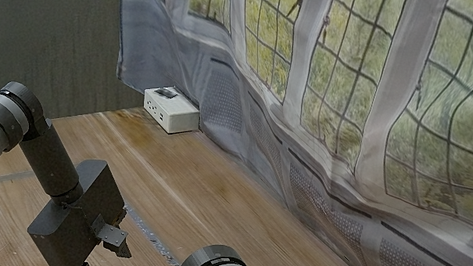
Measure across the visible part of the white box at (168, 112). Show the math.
Actual size ≈ 8.6 cm
Edge pixels: (157, 123), (184, 97)
Size in the image = √((184 − 157)² + (123 − 97)²) = 37 px
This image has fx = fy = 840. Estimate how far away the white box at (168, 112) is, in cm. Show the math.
Distance = focal length × actual size ÷ size in the image = 840 × 8.6 ÷ 37 = 195.2 cm
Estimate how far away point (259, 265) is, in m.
1.385
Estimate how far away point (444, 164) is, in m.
1.051
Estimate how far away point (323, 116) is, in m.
1.269
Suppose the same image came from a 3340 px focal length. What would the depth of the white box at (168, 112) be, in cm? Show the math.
Distance = focal length × actual size ÷ size in the image = 3340 × 8.6 ÷ 37 = 776.3 cm
